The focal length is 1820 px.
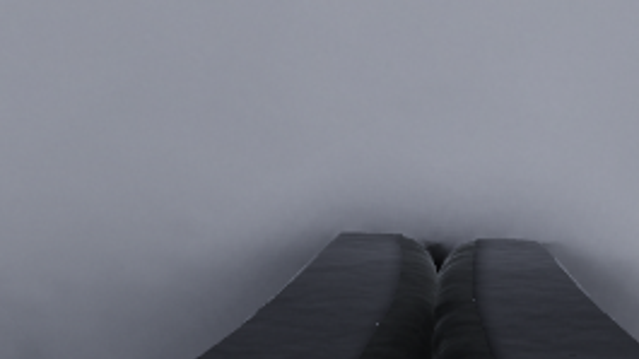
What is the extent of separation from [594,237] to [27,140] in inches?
1.34

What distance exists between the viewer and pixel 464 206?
10.9cm

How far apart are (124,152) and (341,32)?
0.049 feet

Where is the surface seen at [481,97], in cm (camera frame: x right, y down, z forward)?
(0.9, -0.5, 10.6)

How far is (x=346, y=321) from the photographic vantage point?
0.088m

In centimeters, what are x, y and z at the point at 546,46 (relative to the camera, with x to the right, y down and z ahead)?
(1.3, -0.8, 10.5)

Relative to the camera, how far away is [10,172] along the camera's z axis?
109 millimetres

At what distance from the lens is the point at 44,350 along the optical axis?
4.48 inches

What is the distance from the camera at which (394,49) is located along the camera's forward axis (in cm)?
10.6

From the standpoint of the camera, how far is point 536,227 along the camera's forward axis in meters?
0.109

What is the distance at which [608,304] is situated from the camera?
110 millimetres

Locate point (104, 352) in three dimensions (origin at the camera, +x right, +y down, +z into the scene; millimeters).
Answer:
(-13, 11, 114)

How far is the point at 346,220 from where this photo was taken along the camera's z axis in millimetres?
110

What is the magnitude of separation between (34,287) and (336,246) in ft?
0.066

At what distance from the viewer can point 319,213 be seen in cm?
11.0
